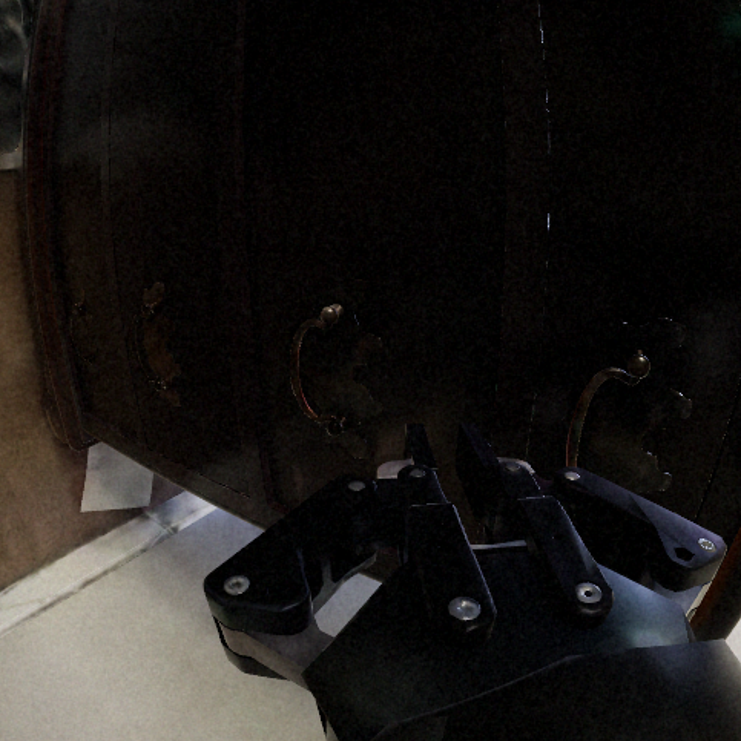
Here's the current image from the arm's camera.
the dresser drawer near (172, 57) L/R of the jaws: Left.
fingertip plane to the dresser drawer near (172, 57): 12.5 cm.
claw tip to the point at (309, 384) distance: 9.8 cm.
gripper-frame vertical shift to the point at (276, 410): 2.0 cm down.
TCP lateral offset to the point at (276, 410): 8.5 cm to the left.
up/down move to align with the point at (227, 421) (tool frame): 3.5 cm down.
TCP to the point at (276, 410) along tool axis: 9.3 cm.
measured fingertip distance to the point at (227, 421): 17.2 cm.
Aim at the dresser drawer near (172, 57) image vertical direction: Up.
